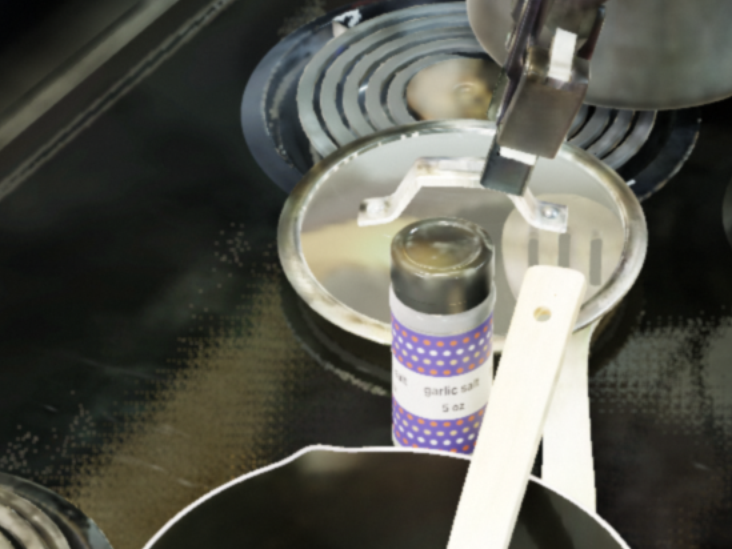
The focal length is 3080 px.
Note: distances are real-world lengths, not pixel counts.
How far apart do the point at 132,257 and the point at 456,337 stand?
23.6cm

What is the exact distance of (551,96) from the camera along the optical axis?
4.370 ft

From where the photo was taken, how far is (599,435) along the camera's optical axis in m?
1.386

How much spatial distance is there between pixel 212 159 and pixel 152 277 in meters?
0.100

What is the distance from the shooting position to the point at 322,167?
1.514 metres

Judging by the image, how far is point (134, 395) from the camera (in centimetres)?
141.3

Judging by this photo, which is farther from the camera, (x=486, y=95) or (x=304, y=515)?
(x=486, y=95)

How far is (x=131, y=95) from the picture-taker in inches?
63.16

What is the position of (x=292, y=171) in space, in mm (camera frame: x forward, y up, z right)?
(1543, 52, -37)

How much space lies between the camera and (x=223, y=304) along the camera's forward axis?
1.465 meters

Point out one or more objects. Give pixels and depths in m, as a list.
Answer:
- wooden spatula (519, 436): 1.206 m

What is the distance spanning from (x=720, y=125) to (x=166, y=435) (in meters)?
0.360

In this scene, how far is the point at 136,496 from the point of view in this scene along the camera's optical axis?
1358 mm

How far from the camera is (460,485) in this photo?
122.4cm

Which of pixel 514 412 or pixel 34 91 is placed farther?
pixel 34 91

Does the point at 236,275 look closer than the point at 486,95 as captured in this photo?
Yes

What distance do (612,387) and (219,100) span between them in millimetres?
302

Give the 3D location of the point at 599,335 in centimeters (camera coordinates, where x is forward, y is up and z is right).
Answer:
(144.2, -2.8, 10.9)
